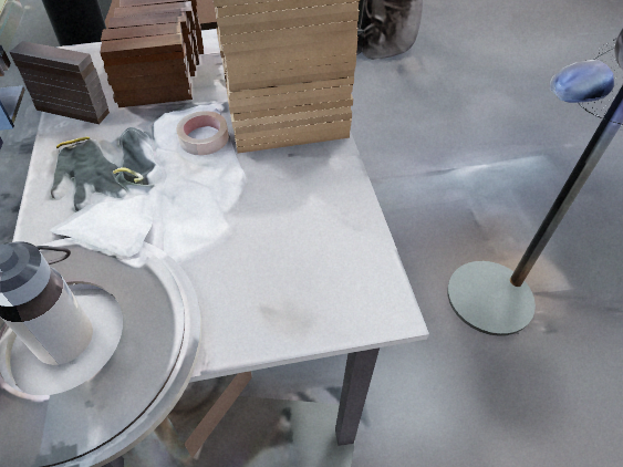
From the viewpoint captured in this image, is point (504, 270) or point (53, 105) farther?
point (504, 270)

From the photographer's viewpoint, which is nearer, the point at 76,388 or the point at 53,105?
the point at 76,388

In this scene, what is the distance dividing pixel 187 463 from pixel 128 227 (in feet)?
2.26

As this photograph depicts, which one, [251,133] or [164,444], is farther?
[164,444]

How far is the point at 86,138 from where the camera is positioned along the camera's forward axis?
1.09 m

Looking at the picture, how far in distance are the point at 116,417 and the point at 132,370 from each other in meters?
0.07

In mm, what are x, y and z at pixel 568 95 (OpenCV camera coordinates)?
(641, -350, 1311)

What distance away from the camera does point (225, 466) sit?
1279mm

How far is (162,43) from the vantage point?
1079 mm

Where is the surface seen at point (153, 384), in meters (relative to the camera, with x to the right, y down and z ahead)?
(-0.236, 0.221, 0.748)

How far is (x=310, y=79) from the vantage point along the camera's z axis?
0.99 metres

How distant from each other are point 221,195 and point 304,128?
9.13 inches

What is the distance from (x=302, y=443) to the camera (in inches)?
51.94

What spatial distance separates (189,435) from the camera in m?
1.21

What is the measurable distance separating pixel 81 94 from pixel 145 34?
0.20 meters

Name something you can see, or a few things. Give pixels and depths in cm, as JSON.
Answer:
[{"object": "crumpled white sheet", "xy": [198, 208], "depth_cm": 98.5}, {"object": "brown board", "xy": [126, 21], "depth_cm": 113.4}]

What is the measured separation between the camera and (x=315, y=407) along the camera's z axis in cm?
137.5

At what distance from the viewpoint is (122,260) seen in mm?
880
